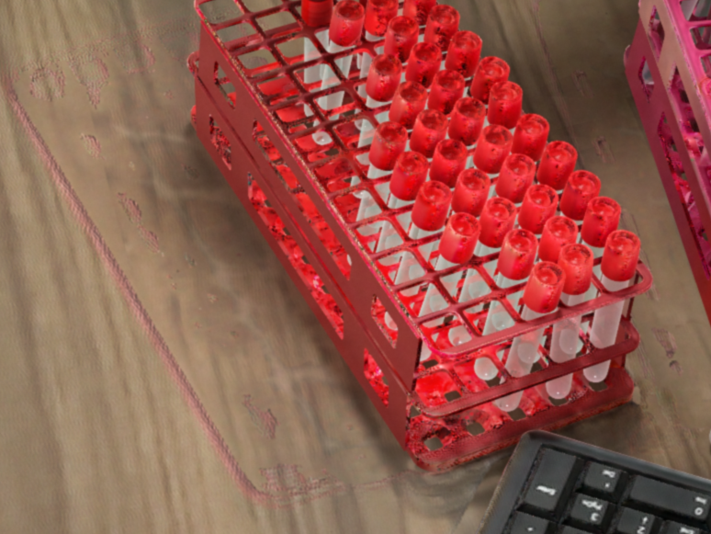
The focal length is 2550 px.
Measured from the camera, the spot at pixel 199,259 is 114.1 centimeters away.
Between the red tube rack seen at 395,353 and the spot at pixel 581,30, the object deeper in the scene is the spot at pixel 581,30.
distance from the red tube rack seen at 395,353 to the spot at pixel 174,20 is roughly 28.4 centimeters
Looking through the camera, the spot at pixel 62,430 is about 106.7 centimeters away.
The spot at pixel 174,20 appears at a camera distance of 125.7 centimeters.
